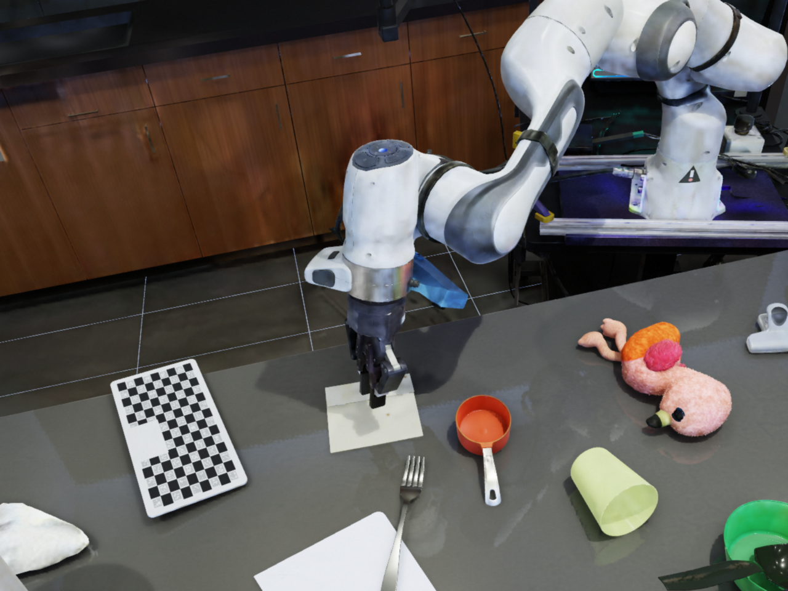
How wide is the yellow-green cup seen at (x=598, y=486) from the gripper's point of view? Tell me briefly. Something like 68 millimeters.
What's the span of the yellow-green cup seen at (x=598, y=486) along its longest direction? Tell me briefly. 103 millimeters end to end.
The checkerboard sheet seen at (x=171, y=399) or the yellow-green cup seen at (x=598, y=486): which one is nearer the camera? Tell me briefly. Closer: the yellow-green cup
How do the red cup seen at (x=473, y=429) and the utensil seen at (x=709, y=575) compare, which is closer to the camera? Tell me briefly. The utensil is nearer the lens.
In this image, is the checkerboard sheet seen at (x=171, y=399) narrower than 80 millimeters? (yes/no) no
